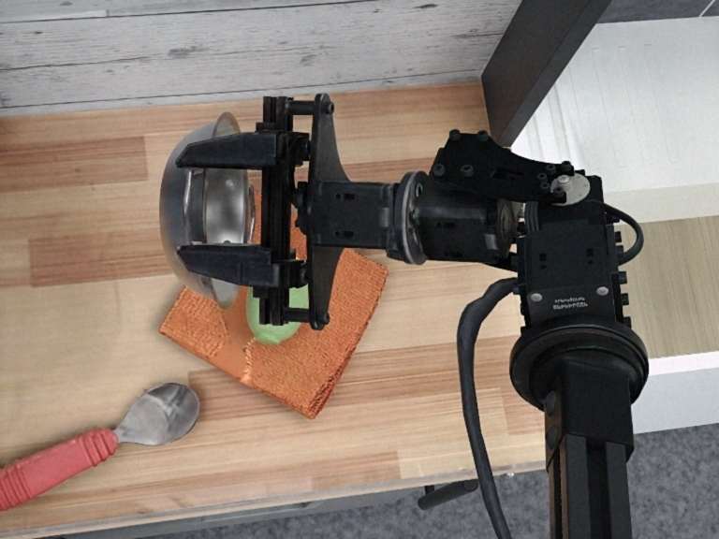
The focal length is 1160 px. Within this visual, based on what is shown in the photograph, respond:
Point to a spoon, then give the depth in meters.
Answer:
(160, 417), 0.676 meters

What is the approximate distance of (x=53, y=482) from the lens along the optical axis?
0.645 metres

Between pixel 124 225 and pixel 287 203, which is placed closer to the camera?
pixel 287 203

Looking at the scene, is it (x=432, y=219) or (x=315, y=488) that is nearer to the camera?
(x=432, y=219)

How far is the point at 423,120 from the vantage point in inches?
29.67

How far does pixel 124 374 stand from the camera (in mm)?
681

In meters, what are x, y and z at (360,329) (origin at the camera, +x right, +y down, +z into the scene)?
(0.001, 0.037, 0.704)

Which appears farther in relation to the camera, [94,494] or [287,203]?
[94,494]

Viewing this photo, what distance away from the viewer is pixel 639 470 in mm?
1331

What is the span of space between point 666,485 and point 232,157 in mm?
968

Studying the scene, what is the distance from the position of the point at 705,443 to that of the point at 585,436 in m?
1.044

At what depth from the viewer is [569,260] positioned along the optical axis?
39.7 centimetres

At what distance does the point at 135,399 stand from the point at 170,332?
4.4 centimetres

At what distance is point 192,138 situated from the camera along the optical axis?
1.833 feet

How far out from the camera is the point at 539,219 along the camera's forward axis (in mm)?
442

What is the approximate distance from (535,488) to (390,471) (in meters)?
0.658

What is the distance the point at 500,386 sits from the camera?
0.711 m

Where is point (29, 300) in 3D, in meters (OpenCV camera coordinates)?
(-0.195, 0.019, 0.685)
